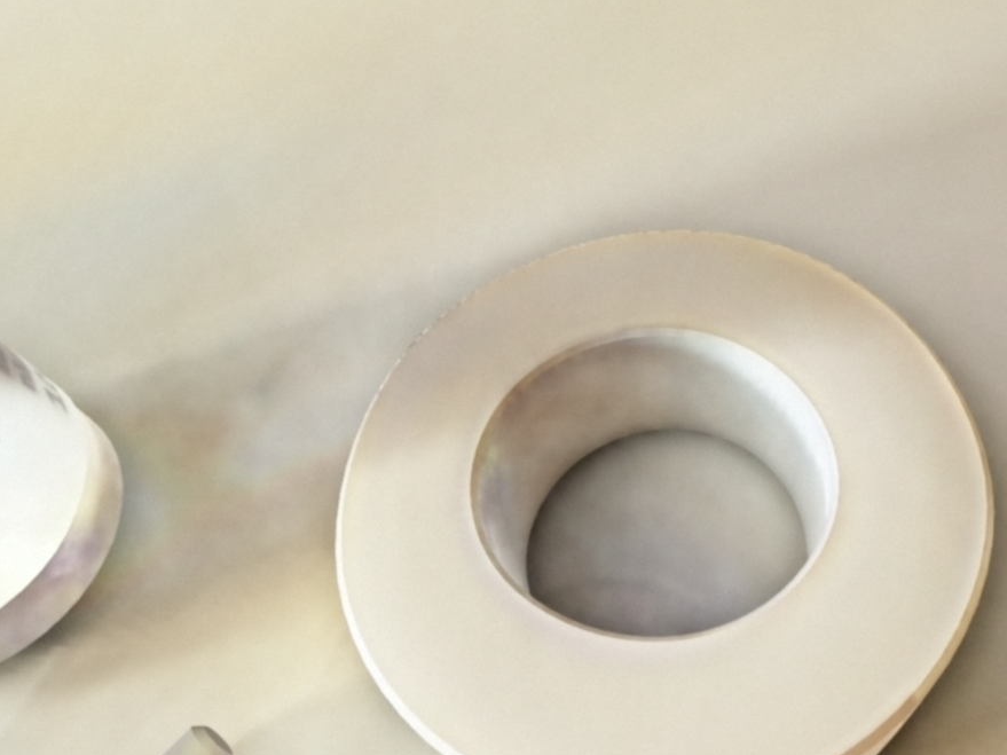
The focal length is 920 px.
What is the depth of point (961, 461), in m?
0.096
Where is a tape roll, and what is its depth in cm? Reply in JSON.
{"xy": [891, 501], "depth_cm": 9.4}
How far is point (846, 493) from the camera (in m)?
0.095
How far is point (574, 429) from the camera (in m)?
0.121
